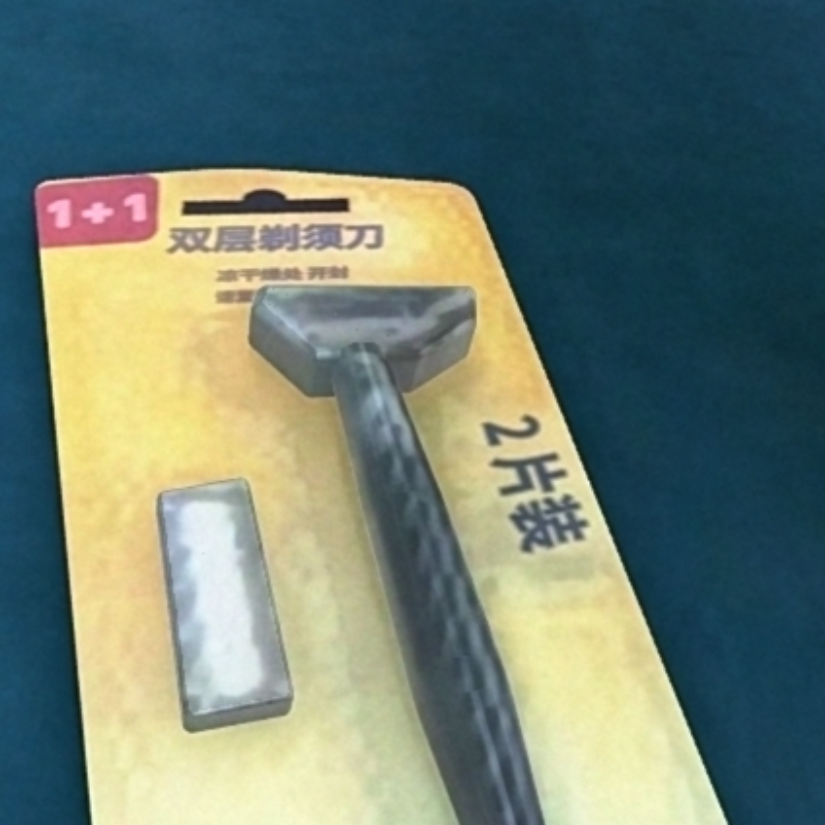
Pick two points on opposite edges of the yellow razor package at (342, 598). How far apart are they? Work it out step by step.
Real span ≈ 9.3 cm
Endpoints: (74, 623), (626, 572)
Span in the image = √((626 - 74)² + (623 - 572)²) = 554 px
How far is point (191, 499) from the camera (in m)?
0.203
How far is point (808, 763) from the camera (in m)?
0.202
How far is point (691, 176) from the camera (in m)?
0.310
